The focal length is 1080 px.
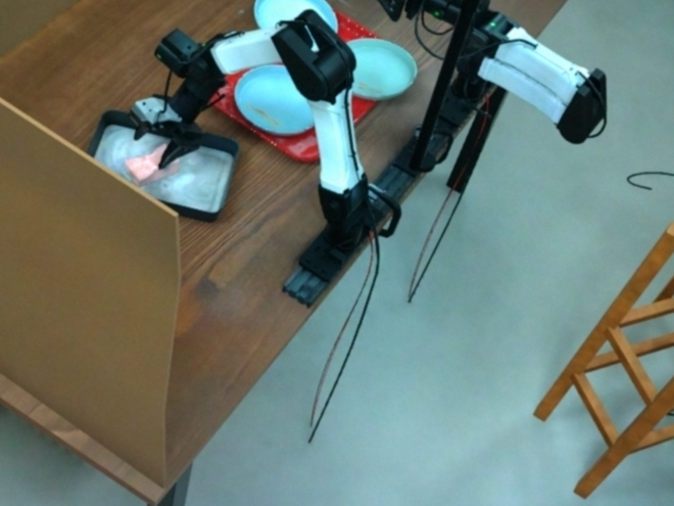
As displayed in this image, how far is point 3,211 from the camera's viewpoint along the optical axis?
136.4 centimetres

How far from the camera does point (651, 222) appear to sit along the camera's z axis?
10.574 ft

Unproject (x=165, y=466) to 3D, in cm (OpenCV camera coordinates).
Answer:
(-27.1, 33.8, 171.9)

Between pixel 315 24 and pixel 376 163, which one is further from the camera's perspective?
pixel 376 163

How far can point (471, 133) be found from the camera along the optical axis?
2.958 m

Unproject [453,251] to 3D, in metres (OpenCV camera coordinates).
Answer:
(0.328, -0.003, 3.018)

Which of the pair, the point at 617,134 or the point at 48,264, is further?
the point at 617,134

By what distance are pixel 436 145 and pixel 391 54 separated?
0.259 meters

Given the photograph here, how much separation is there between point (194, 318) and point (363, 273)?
108.5 centimetres

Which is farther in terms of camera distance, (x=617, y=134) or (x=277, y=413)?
(x=617, y=134)

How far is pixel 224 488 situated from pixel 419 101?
0.990 metres

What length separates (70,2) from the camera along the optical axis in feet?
7.389

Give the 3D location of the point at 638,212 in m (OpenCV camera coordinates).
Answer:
(0.913, -0.124, 3.237)

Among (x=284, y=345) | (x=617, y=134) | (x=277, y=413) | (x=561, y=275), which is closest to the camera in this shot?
(x=284, y=345)

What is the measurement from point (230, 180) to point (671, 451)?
146.3 centimetres

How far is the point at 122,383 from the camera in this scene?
1.516 meters

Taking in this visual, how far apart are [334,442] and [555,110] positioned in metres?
0.990

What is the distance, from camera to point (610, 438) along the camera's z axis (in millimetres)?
2476

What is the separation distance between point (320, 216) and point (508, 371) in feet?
3.213

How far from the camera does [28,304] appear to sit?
1514mm

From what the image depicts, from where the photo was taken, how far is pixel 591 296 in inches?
118.83

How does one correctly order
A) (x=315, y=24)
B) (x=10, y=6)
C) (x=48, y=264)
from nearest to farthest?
(x=48, y=264) < (x=315, y=24) < (x=10, y=6)

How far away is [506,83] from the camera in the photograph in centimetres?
217.0
